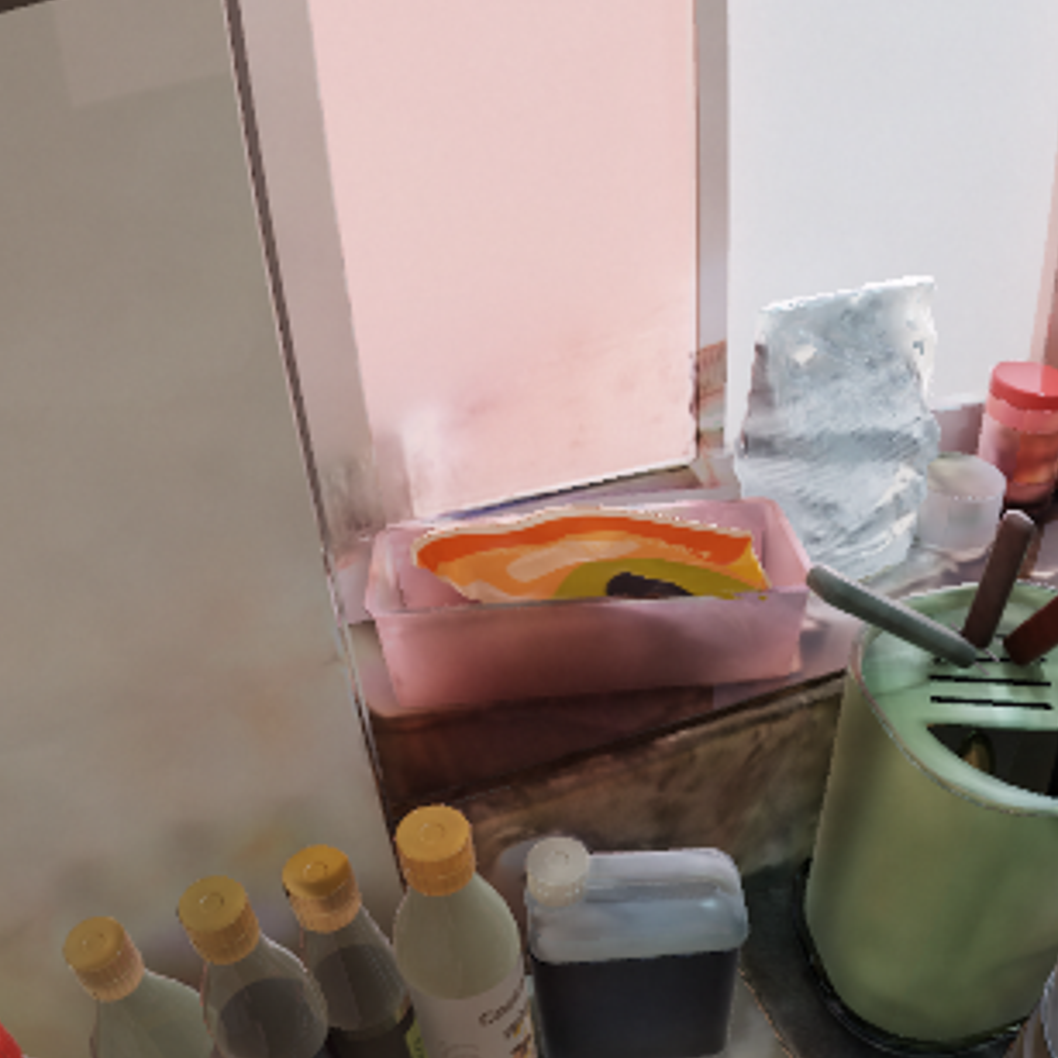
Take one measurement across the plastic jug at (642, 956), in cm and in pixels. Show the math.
True size ≈ 11.3 cm
Endpoints: (530, 967), (740, 948)
Size in pixels = √((740 - 530)² + (967 - 948)²) = 211 px
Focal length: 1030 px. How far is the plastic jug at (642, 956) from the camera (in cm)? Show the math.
Distance from the camera = focal length · true size / size in pixels = 1030 · 11.3 / 211 = 55.2 cm
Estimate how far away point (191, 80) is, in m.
0.301
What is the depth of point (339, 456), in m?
0.613
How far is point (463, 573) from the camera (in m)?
0.548
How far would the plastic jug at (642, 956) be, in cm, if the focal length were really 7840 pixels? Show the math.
Distance from the camera = focal length · true size / size in pixels = 7840 · 11.3 / 211 = 419.9 cm
